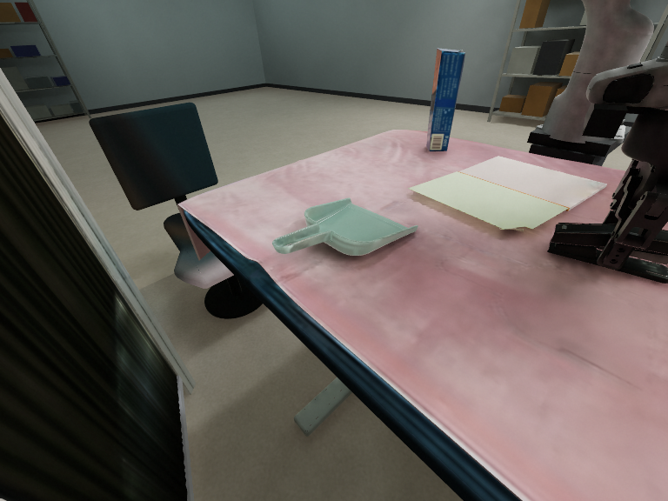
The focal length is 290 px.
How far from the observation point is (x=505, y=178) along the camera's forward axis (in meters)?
0.584

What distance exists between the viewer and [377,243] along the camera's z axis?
0.399 metres

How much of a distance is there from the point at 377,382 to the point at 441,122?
2.161 feet

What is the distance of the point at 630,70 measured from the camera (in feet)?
0.889

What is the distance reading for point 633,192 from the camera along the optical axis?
0.310 m

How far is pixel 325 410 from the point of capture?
0.924 meters

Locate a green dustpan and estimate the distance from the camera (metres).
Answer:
(357, 239), 0.443 metres

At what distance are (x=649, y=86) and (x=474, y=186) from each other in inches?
11.66

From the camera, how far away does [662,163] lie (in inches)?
10.95

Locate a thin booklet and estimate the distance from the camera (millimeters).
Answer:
[539, 189], 540 millimeters

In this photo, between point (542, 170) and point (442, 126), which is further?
point (442, 126)

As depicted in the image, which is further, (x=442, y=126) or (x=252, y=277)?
(x=442, y=126)

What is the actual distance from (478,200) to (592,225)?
6.50 inches

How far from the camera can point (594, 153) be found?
2.248ft

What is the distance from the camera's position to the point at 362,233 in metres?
0.456

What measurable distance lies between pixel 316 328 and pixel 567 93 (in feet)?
2.715

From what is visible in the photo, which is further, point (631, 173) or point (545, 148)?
point (545, 148)

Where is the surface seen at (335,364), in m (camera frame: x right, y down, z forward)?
(0.001, 0.111, 0.285)

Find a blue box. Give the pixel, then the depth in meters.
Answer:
(449, 70), 0.648 meters

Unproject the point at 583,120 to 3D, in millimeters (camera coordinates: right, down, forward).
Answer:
(579, -302, 678)
